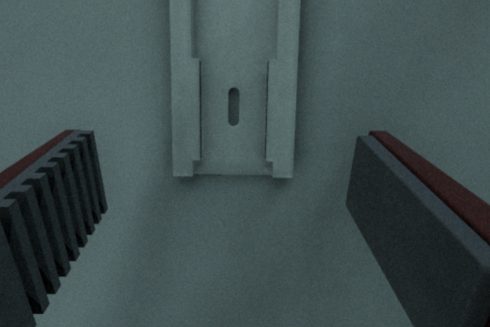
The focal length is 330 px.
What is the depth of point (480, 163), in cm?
11.8
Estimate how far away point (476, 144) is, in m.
0.117
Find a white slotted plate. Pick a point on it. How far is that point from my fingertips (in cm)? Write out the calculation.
Where the fingertips would meet: at (225, 170), depth ~ 7.7 cm
White slotted plate: at (230, 38), depth ~ 10.9 cm
Ahead = object depth - fingertip depth = 10.9 - 7.7 = 3.2 cm
Right of the fingertips ~ 0.1 cm
Down from the fingertips ~ -4.2 cm
Straight-line distance = sqrt(ahead**2 + right**2 + down**2) = sqrt(3.2**2 + 0.1**2 + (-4.2)**2) = 5.3 cm
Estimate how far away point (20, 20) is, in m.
0.112
